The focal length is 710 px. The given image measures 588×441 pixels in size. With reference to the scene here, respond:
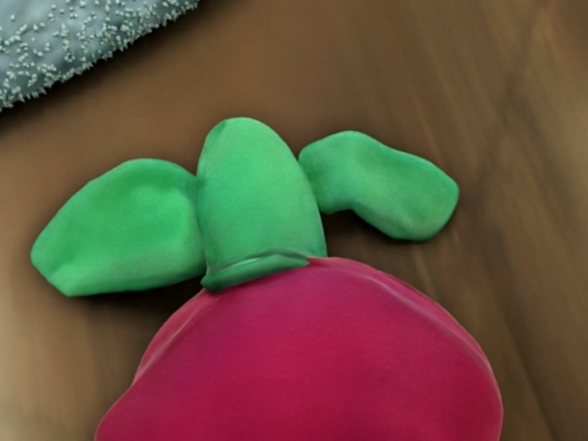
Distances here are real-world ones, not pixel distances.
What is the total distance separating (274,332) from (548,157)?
0.315 ft

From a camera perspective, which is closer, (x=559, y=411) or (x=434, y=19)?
(x=559, y=411)

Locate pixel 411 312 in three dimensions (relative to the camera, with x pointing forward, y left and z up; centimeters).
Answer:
(10.8, -1.7, -1.4)

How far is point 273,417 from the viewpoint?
9.3 centimetres

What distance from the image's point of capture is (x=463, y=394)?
102 mm

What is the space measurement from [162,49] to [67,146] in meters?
0.034

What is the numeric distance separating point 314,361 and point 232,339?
0.49 inches

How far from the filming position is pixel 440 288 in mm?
151

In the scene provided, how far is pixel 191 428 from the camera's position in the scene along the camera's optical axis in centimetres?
9.4

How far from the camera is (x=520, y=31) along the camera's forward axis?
18.5 centimetres

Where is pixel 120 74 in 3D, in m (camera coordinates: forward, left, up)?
(0.162, 0.040, 0.033)

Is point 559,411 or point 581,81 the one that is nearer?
point 559,411

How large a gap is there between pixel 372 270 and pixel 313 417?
0.117 ft

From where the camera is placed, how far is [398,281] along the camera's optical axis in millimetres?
122

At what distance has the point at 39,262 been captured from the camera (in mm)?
132

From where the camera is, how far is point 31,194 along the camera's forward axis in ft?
0.478

